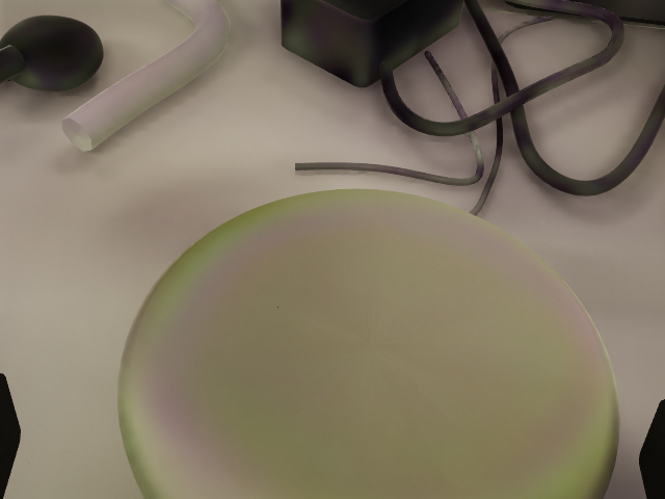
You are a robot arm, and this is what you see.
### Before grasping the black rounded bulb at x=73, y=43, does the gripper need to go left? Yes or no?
yes

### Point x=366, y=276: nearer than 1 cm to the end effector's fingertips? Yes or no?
no

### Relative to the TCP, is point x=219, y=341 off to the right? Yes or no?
no

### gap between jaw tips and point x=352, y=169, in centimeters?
The fingertips are 18.0 cm from point x=352, y=169.

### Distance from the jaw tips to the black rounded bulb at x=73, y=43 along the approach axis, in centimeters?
Looks like 21.3 cm.

